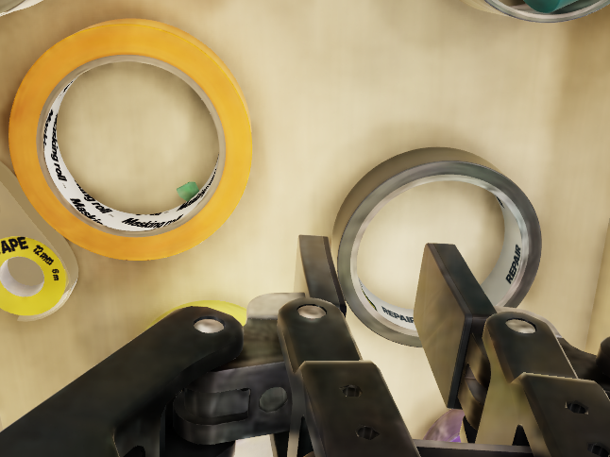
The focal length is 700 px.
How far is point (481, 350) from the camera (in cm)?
12.8
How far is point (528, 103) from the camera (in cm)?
32.3
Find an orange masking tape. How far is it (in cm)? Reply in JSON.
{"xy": [157, 241], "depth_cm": 32.4}
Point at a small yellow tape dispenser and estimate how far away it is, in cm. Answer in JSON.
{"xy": [24, 245], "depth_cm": 33.6}
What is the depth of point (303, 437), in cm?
10.2
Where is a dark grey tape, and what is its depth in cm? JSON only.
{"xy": [380, 189], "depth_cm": 31.3}
